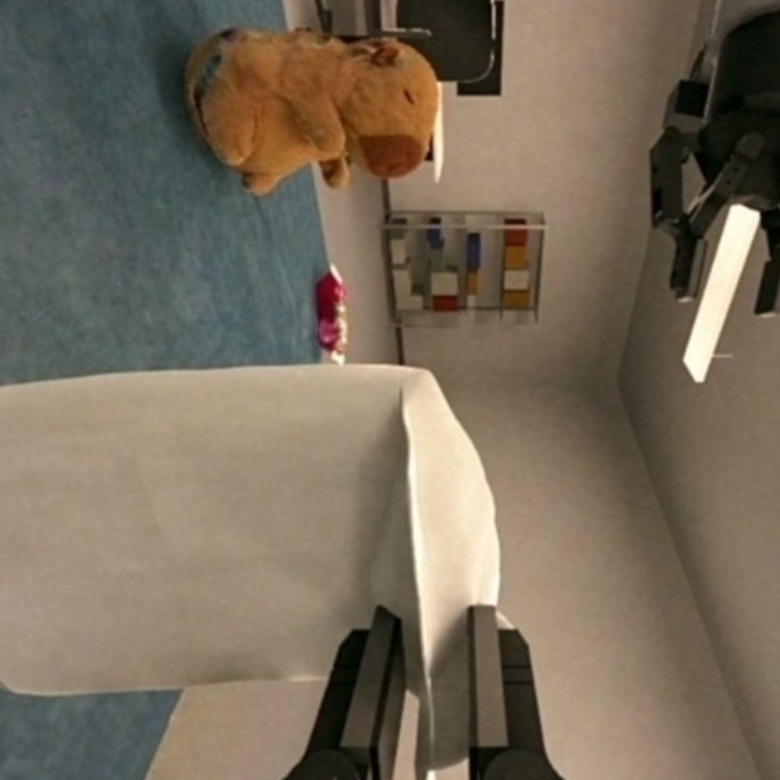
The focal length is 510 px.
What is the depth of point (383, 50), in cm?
43.3
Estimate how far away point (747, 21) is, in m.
0.316
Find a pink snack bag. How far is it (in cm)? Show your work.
Location: (325, 297)
Endpoints: (329, 271), (332, 357)
Size in pixels = sqrt((332 - 329)^2 + (357 - 271)^2) = 86 px
Actual size ≈ 14.7 cm
Depth = focal length * actual size / size in pixels = 510 * 14.7 / 86 = 87.2 cm
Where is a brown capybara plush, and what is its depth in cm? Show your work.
Location: (279, 128)
Endpoints: (188, 108), (435, 118)
Size in pixels = sqrt((435 - 188)^2 + (118 - 108)^2) = 247 px
Actual size ≈ 21.5 cm
Depth = focal length * actual size / size in pixels = 510 * 21.5 / 247 = 44.4 cm
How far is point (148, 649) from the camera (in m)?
0.139
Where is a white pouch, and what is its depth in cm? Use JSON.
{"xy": [145, 528], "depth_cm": 11.5}
